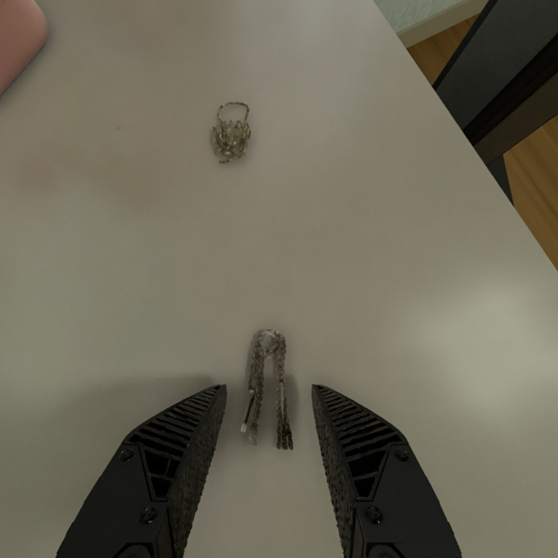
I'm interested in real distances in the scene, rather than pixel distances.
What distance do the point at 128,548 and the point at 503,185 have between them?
2.858ft

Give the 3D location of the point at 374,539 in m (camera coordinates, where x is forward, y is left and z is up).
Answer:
(0.069, -0.024, -0.066)

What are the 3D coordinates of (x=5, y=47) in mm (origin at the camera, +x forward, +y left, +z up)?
(171, 171, 145)

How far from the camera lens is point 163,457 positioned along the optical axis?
0.303ft

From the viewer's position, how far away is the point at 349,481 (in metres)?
0.08

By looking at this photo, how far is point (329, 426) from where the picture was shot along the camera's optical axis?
0.11 m

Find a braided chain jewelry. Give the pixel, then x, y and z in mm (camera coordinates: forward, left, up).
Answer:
(262, 355), at (158, 10, -44)

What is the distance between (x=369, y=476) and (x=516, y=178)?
4.164ft

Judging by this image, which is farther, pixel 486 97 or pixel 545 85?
pixel 486 97

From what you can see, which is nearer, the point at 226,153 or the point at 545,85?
the point at 226,153

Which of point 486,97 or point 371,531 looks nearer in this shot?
point 371,531

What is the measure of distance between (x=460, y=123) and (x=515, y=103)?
0.263 feet

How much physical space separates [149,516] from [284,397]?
90mm

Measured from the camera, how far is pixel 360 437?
100mm

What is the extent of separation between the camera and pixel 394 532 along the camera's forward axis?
0.07 m

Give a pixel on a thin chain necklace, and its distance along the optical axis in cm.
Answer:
(232, 135), 17.6 cm

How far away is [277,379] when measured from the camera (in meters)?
0.16

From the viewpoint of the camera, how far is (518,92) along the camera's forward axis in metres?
0.32

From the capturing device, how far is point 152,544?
0.223 ft
